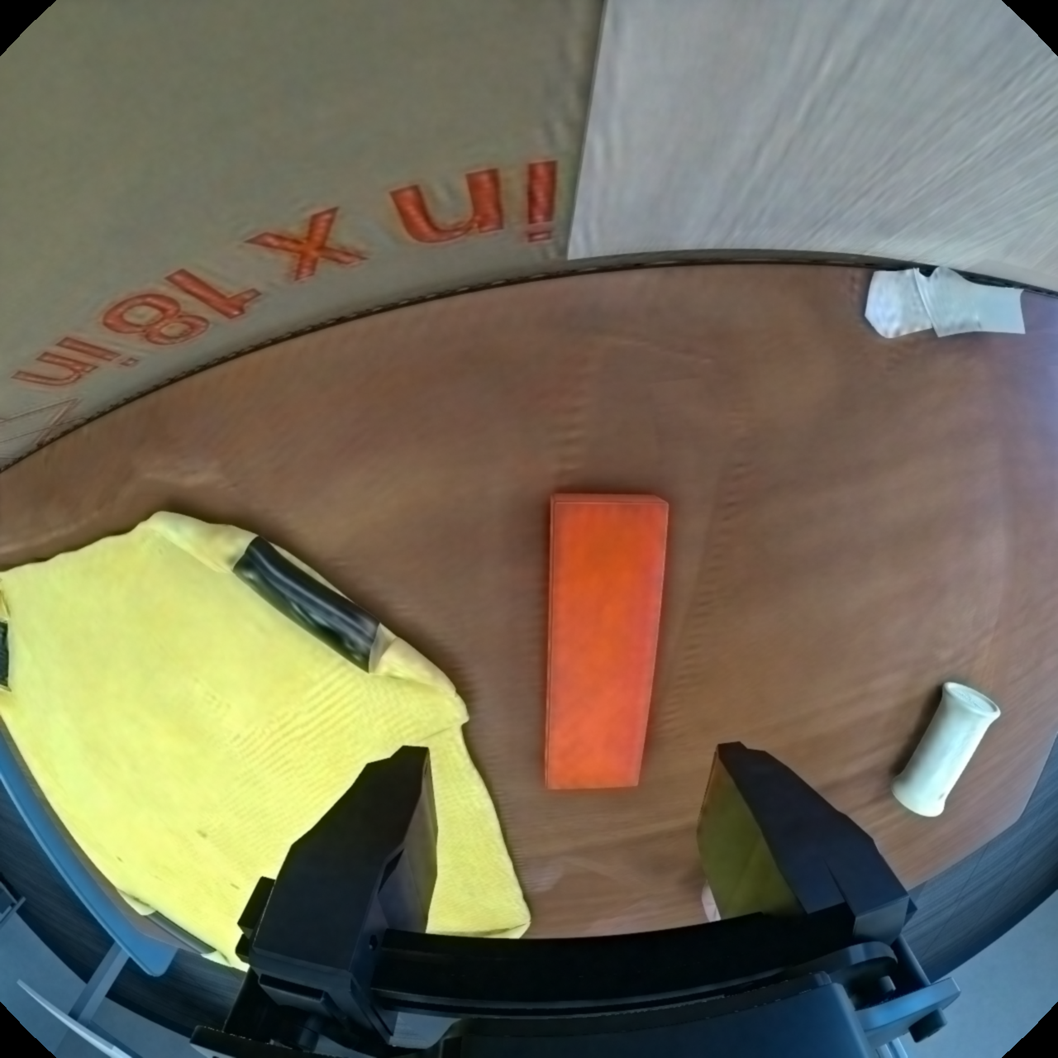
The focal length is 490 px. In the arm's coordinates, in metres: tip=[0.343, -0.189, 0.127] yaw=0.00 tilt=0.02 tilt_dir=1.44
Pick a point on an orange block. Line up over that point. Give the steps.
Orange block: pixel (598, 723)
Spot straight below the gripper: (559, 693)
Error right in the picture ≈ 0.012 m
Error up in the picture ≈ -0.010 m
Picture right, in the arm's axes = (cos(yaw), sin(yaw)) = (cos(0.00), sin(0.00)) = (1.000, 0.000)
Picture up, in the arm's axes = (-sin(yaw), cos(yaw)) = (0.000, 1.000)
Move = error right × picture right + error up × picture up = 0.012 × (1.000, 0.000) + (-0.010) × (0.000, 1.000) = (0.012, -0.010) m
New position = tip + move = (0.343, -0.189) + (0.012, -0.010) = (0.355, -0.199) m
Distance to move = √(0.012² + (-0.010)²) = 0.016 m
Lined up before moving (within 0.02 m)? 0.016 < 0.02, so yes
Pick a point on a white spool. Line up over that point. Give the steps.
White spool: pixel (954, 737)
Spot straight below the gripper: (559, 693)
Error right in the picture ≈ 0.155 m
Error up in the picture ≈ -0.034 m
Picture right, in the arm's axes = (cos(yaw), sin(yaw)) = (cos(0.00), sin(0.00)) = (1.000, 0.000)
Picture up, in the arm's axes = (-sin(yaw), cos(yaw)) = (0.000, 1.000)
Move = error right × picture right + error up × picture up = 0.155 × (1.000, 0.000) + (-0.034) × (0.000, 1.000) = (0.155, -0.034) m
New position = tip + move = (0.343, -0.189) + (0.155, -0.034) = (0.498, -0.223) m
Distance to move = √(0.155² + (-0.034)²) = 0.159 m
Lined up before moving (within 0.02 m)? 0.159 ≥ 0.02, so no
